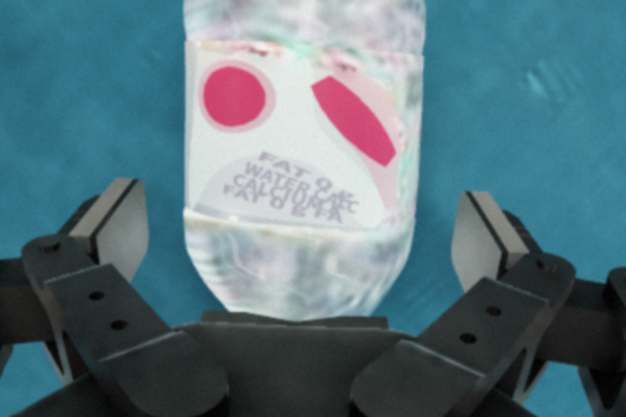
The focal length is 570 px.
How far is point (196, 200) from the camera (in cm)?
14.8
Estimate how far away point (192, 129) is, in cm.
14.8
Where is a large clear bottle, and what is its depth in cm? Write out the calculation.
Position in the image: (313, 229)
Edge pixels: (183, 10), (425, 13)
Size in pixels = √((425 − 183)² + (13 − 10)²) = 242 px
Real size ≈ 6.5 cm
Depth = focal length × real size / size in pixels = 570 × 6.5 / 242 = 15.3 cm
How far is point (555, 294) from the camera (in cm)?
9.7
